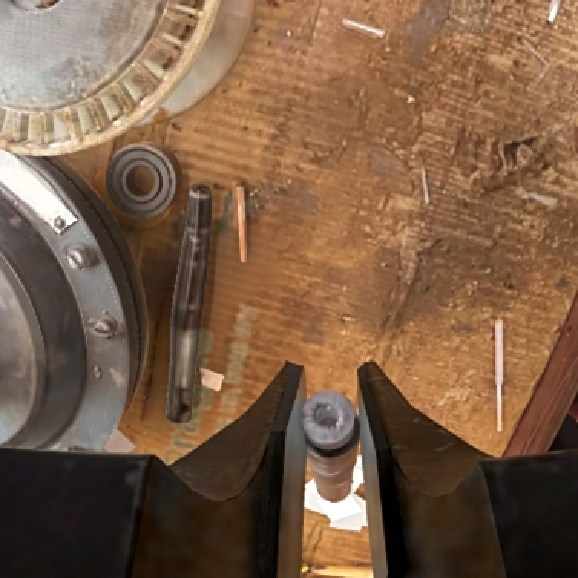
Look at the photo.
- In the actual world, the grey-purple rod @ (325, 419) is how far from the dark brown rod @ (201, 221)? Report lengths in mm.
- 148 mm
- Does the dark brown rod @ (201, 221) lie farther from the camera than the grey-purple rod @ (325, 419)? Write 1 for yes and 0 for no.
- 1
- Could you estimate how far the point at (147, 546) is from the camera? Report lengths in mm.
- 34 mm
